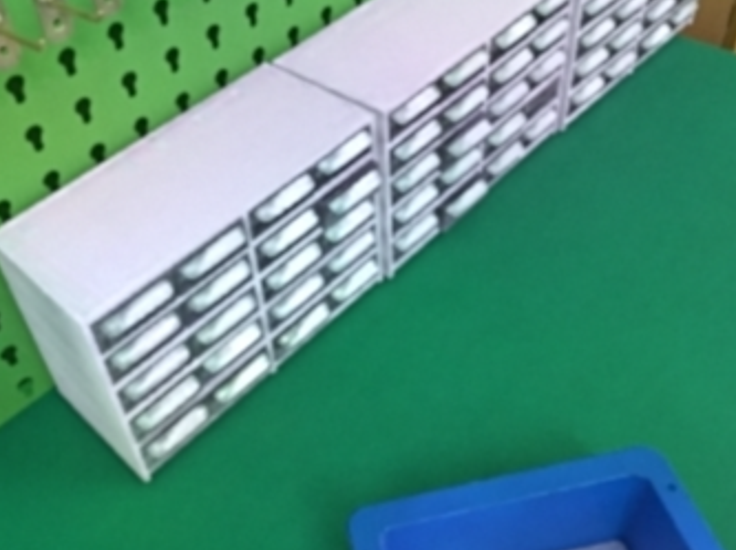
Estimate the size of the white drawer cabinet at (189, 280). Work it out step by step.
Actual size ≈ 36.0 cm
Endpoints: (48, 369), (378, 163)
Size in the image = √((378 - 48)² + (369 - 163)²) = 389 px
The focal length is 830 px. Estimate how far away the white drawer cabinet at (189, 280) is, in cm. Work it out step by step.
Distance from the camera = focal length · actual size / size in the image = 830 · 36.0 / 389 = 76.8 cm
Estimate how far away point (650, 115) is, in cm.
105.3
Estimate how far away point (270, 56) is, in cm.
86.0
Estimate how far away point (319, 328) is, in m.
0.857
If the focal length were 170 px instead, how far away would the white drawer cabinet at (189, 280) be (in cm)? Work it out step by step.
Distance from the camera = focal length · actual size / size in the image = 170 · 36.0 / 389 = 15.7 cm
